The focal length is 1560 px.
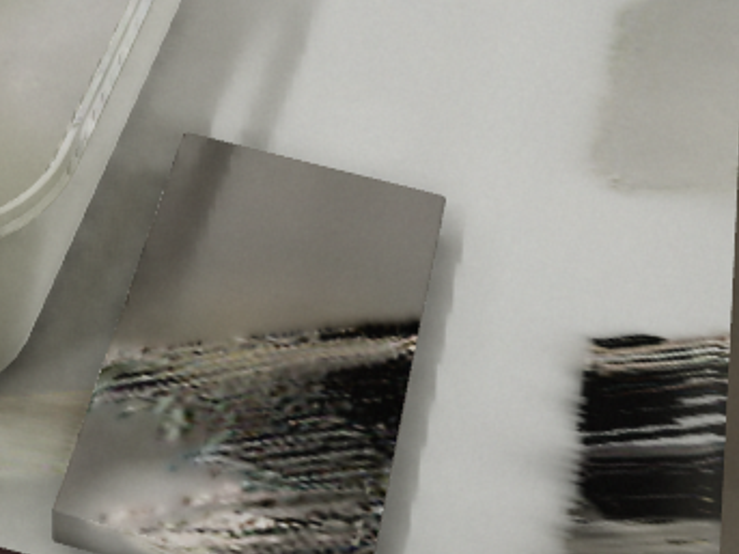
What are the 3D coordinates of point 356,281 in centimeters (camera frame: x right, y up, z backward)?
(-0.5, -0.2, -58.9)

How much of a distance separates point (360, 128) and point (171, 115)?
8.1cm

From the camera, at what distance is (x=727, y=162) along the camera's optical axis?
0.685 m

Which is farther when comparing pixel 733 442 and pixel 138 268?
pixel 733 442

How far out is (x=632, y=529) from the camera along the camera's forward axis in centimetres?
57.7

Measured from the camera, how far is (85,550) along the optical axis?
537 mm

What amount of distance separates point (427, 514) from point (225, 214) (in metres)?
0.134

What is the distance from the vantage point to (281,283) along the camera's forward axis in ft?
1.914

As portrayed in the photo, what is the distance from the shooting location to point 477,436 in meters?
0.588

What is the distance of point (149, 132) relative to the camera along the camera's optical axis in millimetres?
645

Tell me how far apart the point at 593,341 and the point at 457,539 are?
104 millimetres

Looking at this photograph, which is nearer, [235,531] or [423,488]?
[235,531]

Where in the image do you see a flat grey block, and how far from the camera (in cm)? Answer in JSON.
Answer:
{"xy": [259, 326], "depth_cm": 57.1}

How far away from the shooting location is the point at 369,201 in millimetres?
612

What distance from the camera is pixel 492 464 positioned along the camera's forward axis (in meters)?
0.582

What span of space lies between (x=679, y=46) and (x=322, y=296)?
0.238m

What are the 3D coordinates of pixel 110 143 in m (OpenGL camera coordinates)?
(-0.103, 0.053, -0.614)

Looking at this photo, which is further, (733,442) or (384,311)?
(733,442)
